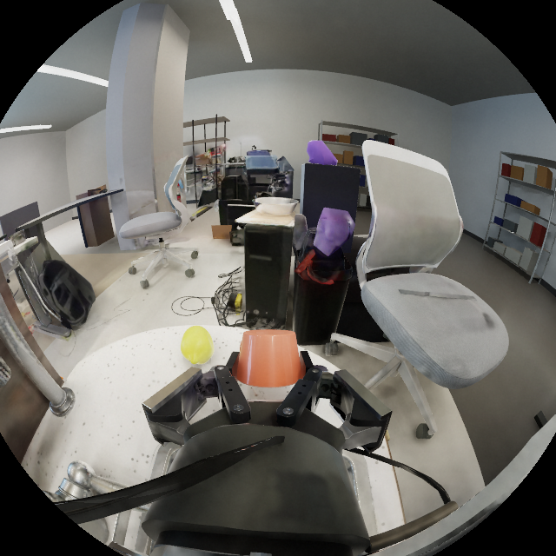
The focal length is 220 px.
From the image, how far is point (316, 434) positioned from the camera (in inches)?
3.41

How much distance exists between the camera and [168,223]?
1.345 metres

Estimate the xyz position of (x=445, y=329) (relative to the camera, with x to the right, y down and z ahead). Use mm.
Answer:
(425, 131, 434)

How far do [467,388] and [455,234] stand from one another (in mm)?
727

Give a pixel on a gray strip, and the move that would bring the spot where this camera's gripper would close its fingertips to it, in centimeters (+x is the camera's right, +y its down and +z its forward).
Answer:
[421, 294], offset (45.1, -2.9, 37.8)

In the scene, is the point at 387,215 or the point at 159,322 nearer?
the point at 387,215

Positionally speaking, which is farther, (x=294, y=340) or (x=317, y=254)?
(x=317, y=254)

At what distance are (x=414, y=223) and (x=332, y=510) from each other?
802mm

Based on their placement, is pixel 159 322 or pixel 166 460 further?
pixel 159 322

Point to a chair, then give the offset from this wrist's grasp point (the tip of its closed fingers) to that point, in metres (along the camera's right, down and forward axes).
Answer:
(447, 355), offset (0.390, 0.096, 0.172)

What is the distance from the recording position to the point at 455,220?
0.618 m

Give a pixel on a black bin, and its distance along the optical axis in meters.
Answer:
(326,272), 0.794 meters

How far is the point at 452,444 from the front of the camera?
1.530 feet

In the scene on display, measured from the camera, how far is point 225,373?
13.8cm

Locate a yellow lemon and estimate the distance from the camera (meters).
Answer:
(196,340), 0.223 meters

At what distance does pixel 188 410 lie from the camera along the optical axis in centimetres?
11.8

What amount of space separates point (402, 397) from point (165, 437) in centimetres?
94.1

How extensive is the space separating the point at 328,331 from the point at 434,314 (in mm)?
534

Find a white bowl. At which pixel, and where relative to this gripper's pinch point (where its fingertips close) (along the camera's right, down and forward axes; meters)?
(277,208), offset (0.006, -0.383, 0.737)

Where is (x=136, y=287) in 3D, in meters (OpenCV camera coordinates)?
(-1.064, 0.075, 1.416)

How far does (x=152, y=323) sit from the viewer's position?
109.2 centimetres

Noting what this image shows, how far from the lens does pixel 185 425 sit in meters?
0.093

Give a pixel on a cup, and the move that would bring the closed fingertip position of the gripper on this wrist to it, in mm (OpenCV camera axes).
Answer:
(267, 354), offset (-1, -21, -37)
